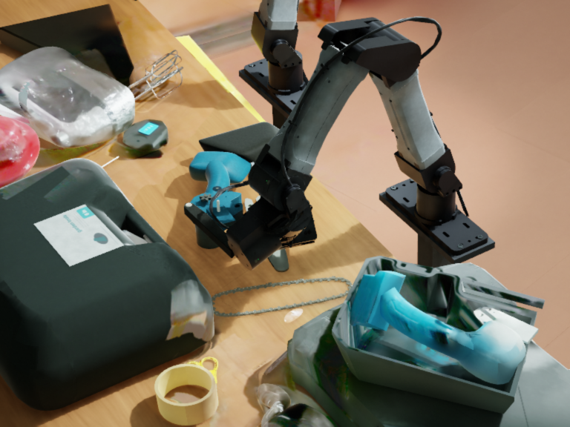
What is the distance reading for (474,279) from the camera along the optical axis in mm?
2453

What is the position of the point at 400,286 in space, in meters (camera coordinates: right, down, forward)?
(0.163, 0.103, 2.329)

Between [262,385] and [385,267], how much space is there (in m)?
0.246

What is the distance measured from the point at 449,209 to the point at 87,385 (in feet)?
2.182

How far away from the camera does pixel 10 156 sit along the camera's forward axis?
264.8 centimetres

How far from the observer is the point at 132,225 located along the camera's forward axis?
100.96 inches

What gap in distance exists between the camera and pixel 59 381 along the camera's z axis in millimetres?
2311

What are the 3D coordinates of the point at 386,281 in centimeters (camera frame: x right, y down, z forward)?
(14.1, 9.5, 229.9)

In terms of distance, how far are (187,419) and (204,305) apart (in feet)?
0.583

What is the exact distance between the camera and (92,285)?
2.353 meters

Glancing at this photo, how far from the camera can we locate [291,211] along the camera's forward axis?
2388 millimetres

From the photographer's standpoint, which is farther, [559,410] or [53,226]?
[53,226]

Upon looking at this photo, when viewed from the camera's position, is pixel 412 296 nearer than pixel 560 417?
No

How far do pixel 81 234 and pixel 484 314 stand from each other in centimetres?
60.7

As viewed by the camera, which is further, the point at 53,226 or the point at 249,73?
the point at 249,73

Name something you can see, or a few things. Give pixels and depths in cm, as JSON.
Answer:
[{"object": "plastic wrapped package", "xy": [66, 90], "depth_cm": 284.5}, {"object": "dark rounded case", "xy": [73, 262], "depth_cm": 239.3}, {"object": "saw chain", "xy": [220, 314], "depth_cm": 250.5}, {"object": "yellow tape roll", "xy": [187, 375], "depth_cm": 237.8}]

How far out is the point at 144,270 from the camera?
2373 millimetres

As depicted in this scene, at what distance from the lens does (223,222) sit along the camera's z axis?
2.538m
